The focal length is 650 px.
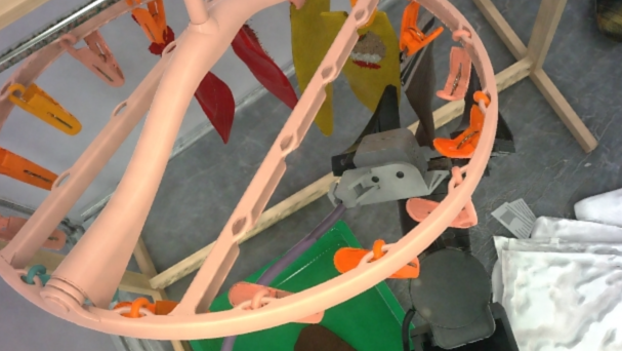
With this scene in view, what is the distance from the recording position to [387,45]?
601mm

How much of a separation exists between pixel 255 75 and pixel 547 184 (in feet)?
1.315

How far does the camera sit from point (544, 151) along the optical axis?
0.851 m

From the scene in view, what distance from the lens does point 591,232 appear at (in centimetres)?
79.9

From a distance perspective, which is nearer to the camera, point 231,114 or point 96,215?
point 231,114

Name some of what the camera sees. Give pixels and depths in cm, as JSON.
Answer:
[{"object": "red sock", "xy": [253, 46], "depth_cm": 58.2}, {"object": "pink hanger", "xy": [168, 104], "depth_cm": 35.3}, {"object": "wooden rack", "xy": [552, 16], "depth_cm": 71.5}]

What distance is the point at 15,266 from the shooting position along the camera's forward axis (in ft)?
1.143

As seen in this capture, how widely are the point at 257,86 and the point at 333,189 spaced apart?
52.8cm

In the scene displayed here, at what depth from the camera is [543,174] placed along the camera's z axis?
0.844 meters

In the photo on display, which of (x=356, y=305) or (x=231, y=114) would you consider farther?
(x=356, y=305)

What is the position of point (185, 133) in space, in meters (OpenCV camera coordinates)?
(-0.188, -0.062, 0.972)

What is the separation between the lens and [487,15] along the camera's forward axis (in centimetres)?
90.3

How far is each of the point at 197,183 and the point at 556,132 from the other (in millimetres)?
499

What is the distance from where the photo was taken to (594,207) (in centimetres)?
80.5

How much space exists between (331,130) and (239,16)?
0.417m

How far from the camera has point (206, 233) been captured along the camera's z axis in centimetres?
91.0

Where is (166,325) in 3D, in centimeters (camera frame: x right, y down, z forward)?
(-6.8, 7.0, 30.3)

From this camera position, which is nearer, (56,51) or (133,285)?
(56,51)
